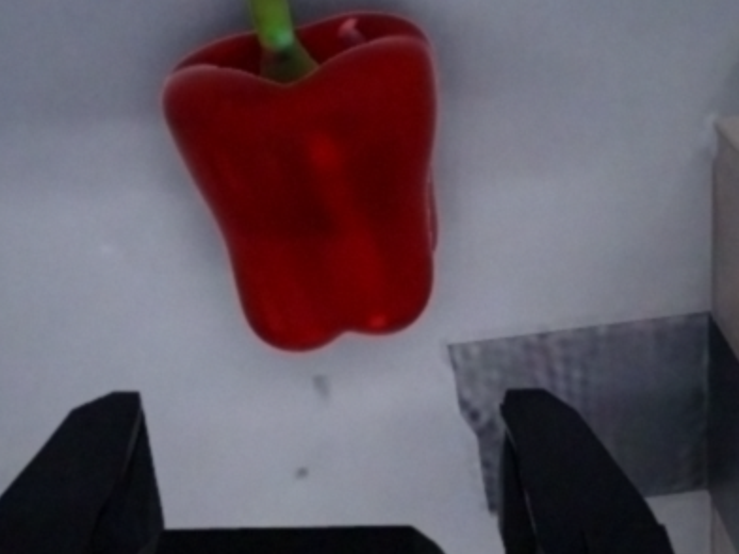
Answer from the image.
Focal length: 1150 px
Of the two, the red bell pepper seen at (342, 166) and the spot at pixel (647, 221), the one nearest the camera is the red bell pepper seen at (342, 166).
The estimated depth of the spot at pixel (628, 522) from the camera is fourteen centimetres.
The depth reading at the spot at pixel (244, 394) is twenty-seven centimetres.
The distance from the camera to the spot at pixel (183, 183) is twenty-five centimetres.
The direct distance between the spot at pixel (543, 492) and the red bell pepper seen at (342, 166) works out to seven centimetres.
